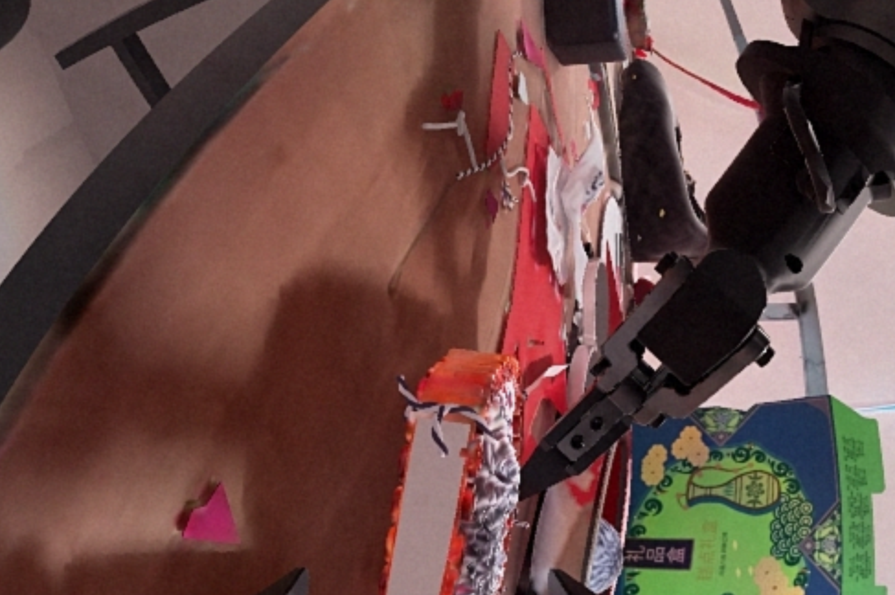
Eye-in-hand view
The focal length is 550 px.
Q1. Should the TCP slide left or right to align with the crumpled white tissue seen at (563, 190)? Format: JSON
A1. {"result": "right"}

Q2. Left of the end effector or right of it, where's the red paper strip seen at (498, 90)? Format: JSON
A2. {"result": "right"}

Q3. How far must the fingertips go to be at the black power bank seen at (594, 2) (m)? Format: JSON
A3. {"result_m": 0.339}

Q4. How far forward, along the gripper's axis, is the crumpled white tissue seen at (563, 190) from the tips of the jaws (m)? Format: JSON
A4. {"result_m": 0.197}

